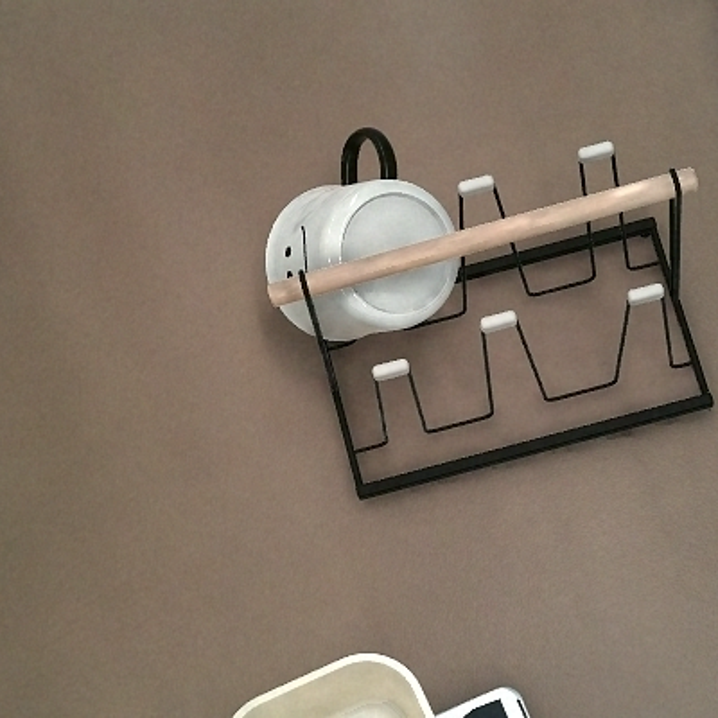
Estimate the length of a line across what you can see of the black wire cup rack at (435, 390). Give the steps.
Physical span ≈ 23.2 cm
Edge pixels: (325, 363), (680, 268)
Span in pixels = √((680 − 325)² + (363 − 268)²) = 367 px
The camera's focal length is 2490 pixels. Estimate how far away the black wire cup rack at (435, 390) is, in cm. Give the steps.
Distance = focal length × physical span / span in pixels = 2490 × 23.2 / 367 = 157.4 cm
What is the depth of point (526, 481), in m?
1.55
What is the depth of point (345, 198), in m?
1.44
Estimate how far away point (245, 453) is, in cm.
156.6
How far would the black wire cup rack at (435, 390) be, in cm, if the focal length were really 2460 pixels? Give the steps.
Distance = focal length × physical span / span in pixels = 2460 × 23.2 / 367 = 155.5 cm
